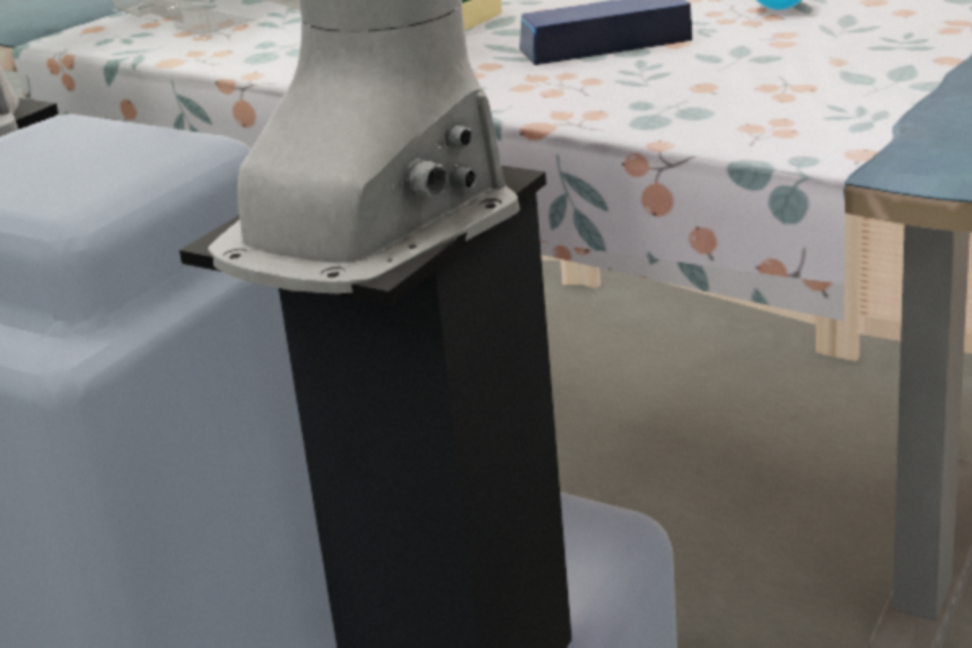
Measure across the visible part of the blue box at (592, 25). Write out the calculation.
True size ~ 16.4 cm
Endpoints: (519, 37), (691, 11)
Size in the image = sqrt((691 - 519)**2 + (37 - 11)**2) = 174 px
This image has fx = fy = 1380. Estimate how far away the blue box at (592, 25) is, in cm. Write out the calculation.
Depth = focal length * true size / size in the image = 1380 * 16.4 / 174 = 130.1 cm
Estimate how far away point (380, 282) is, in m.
0.862
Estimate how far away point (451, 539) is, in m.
1.015
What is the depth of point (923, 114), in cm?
109.5
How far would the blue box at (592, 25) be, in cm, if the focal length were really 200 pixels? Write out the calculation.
Depth = focal length * true size / size in the image = 200 * 16.4 / 174 = 18.9 cm
